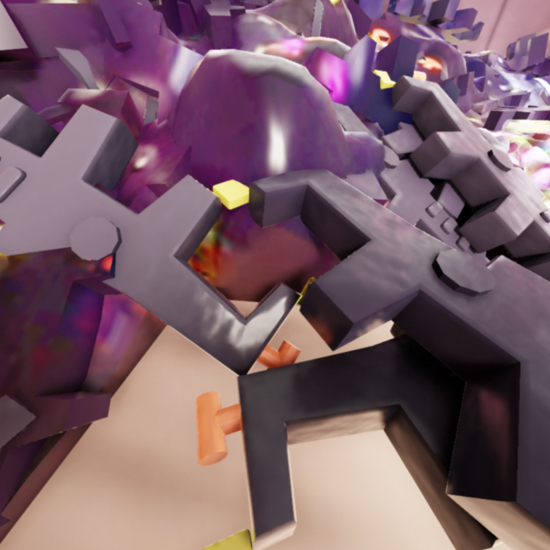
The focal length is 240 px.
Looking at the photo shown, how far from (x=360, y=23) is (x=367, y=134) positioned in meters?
0.139

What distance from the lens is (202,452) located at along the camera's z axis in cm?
4.1

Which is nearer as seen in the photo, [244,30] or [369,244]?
[369,244]

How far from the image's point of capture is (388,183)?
7.6 centimetres

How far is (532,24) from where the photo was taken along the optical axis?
40.1cm

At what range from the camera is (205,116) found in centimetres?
6.3

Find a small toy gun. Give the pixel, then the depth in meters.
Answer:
(65, 203), 0.052 meters

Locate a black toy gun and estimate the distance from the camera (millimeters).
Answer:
[548,478], 27 millimeters

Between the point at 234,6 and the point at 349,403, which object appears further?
the point at 234,6

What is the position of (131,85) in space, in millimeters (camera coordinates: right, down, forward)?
(-50, -66, 77)

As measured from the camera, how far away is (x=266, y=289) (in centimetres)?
7.9

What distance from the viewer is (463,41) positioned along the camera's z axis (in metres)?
0.219

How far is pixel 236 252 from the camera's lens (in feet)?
0.234

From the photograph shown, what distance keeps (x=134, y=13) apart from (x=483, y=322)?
12.8 centimetres

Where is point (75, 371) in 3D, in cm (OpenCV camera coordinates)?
(-4.2, 2.0, 5.1)

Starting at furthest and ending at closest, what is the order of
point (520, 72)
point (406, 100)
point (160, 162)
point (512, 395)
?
1. point (520, 72)
2. point (406, 100)
3. point (160, 162)
4. point (512, 395)

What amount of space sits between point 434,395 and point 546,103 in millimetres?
354

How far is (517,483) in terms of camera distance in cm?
2.7

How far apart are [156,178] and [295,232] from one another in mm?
42
